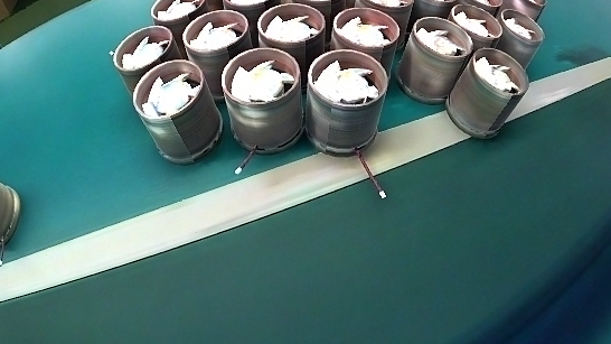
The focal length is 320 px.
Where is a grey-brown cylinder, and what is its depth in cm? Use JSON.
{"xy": [264, 113], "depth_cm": 21.1}
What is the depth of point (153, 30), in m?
0.239
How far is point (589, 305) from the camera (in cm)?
21.2
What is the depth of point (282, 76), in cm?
23.6
